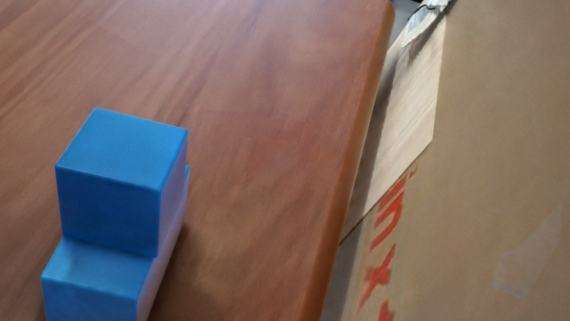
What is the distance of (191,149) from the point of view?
26.6cm

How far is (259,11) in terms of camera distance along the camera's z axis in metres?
0.372

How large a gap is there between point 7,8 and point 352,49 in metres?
0.194

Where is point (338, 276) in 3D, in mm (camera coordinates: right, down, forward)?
(25, 55, 286)

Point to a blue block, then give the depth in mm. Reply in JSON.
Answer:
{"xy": [89, 273], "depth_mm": 173}

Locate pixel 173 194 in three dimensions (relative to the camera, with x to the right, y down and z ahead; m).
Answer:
(-0.034, 0.010, 0.183)

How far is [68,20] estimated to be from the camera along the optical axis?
327 millimetres

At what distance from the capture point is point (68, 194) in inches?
6.62

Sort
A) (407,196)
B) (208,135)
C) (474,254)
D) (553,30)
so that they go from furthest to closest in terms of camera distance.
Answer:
(208,135)
(407,196)
(553,30)
(474,254)

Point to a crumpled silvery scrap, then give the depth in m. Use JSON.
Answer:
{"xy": [440, 3], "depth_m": 0.363}

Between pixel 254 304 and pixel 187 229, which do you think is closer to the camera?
pixel 254 304

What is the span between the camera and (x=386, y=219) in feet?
0.864

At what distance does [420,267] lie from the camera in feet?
0.659

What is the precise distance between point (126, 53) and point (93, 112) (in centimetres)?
14.0

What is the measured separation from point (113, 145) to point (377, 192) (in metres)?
0.156

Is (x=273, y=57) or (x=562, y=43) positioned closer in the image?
(x=562, y=43)

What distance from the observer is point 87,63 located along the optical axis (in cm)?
30.0

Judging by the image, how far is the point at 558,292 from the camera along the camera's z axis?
0.414 ft

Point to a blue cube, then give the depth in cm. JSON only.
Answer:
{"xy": [133, 161], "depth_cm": 16.9}

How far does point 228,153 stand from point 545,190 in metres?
0.147
